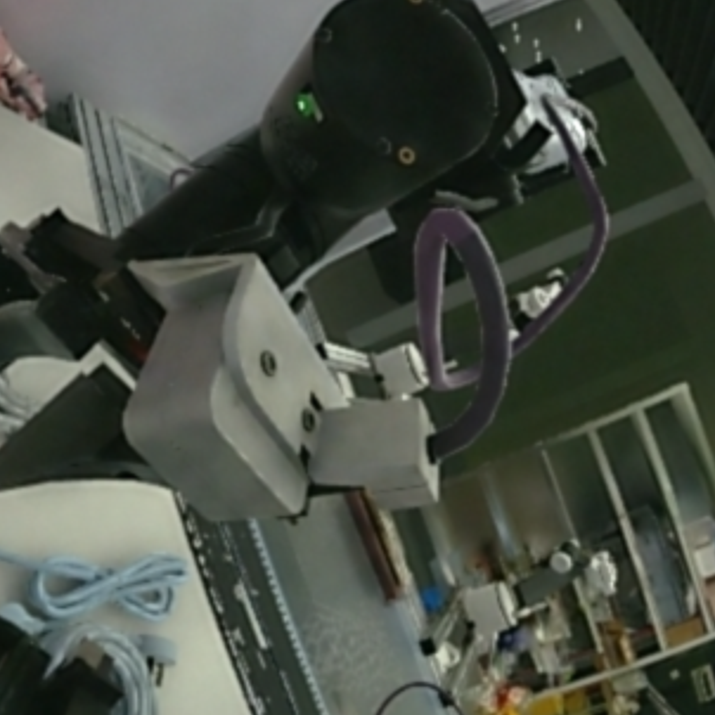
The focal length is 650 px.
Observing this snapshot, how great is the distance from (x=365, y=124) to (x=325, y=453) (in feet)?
0.273

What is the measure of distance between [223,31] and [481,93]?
0.650 m

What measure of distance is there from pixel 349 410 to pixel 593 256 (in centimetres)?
16.1

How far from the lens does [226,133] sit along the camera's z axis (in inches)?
36.34

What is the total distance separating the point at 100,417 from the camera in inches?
9.20

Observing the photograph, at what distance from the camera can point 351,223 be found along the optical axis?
24.4cm

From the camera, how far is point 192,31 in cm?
68.5

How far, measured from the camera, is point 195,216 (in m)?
0.208

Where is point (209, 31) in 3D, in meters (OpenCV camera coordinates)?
(-0.175, -0.390, 0.696)

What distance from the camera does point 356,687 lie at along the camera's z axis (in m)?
0.747

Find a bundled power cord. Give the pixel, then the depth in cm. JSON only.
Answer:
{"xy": [102, 588], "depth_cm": 41.6}

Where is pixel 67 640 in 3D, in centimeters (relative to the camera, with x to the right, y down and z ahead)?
(-18.1, 17.7, 35.2)

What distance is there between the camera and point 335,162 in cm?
17.3

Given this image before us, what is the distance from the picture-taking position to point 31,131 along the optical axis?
0.585 meters

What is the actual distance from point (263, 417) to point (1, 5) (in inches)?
24.78
